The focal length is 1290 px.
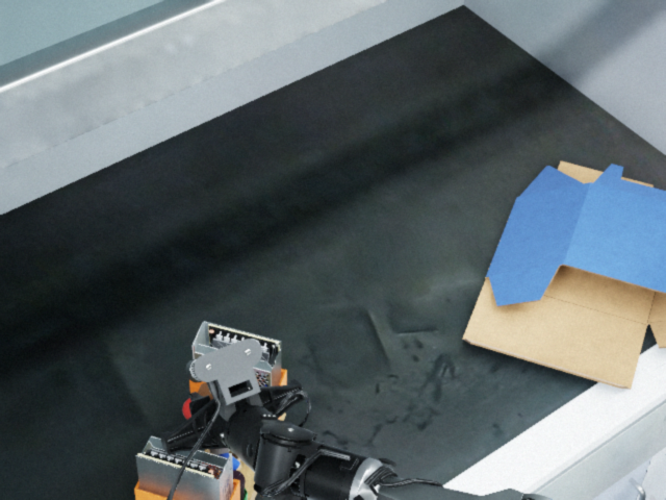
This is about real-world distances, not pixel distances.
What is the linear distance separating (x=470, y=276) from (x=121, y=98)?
3.416 feet

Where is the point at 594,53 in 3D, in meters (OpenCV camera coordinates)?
(0.420, -0.315, 2.072)

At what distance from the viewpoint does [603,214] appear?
184.1 centimetres

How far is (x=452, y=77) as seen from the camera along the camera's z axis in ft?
7.072

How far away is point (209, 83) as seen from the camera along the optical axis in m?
2.011

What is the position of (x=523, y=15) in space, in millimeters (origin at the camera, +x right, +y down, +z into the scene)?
(322, -395, 2174)

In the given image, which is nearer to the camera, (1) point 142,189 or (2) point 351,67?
(1) point 142,189

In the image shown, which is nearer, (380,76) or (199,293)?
(199,293)

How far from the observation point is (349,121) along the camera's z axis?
2.071 m

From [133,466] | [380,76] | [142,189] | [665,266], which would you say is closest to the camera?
[133,466]

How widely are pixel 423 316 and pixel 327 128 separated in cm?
41.1

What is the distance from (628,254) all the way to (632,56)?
38.0 centimetres

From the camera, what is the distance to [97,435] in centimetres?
163.9

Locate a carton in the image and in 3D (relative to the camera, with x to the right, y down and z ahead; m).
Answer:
(553,276), at (0.301, 0.036, 1.764)

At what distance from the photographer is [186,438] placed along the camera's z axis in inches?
54.53

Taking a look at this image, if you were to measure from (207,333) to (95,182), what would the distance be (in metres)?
0.486

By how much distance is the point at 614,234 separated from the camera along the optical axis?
1813mm

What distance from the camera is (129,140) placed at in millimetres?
1976
